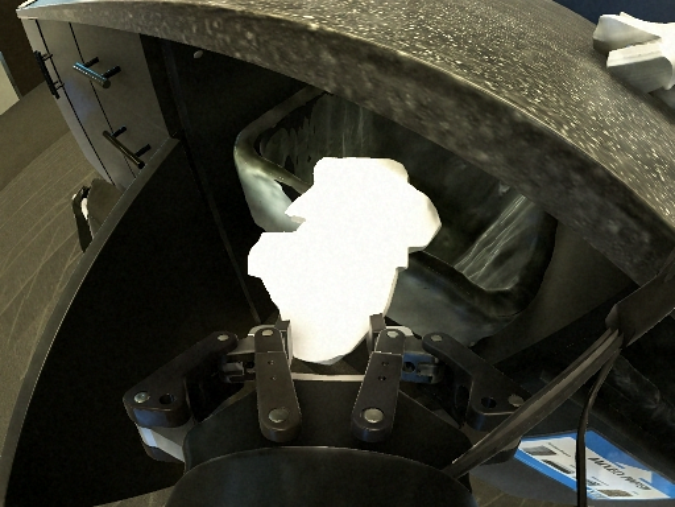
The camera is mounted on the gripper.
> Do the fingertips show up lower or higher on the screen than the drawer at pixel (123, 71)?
lower
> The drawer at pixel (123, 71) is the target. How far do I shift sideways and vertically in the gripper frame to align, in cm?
left 26.8 cm, then up 22.7 cm
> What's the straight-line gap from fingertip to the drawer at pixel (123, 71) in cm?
about 39.6 cm
